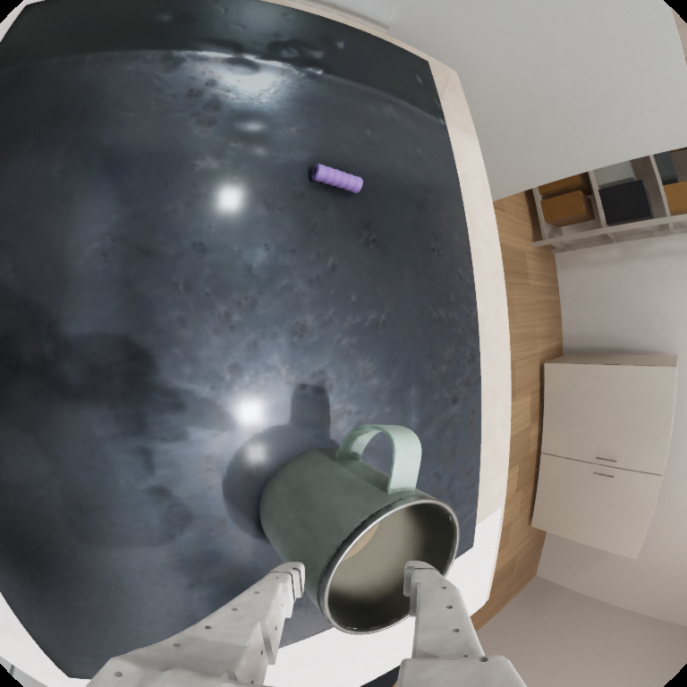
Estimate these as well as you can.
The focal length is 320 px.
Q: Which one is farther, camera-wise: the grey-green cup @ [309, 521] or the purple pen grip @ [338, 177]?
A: The purple pen grip
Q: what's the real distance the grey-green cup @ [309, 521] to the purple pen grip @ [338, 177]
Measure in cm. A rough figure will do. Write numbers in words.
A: Twenty-two centimetres
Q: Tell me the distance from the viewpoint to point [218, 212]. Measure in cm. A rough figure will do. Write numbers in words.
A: Eighteen centimetres
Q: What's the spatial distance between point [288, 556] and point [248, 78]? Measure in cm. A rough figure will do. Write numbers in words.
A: Thirty-two centimetres
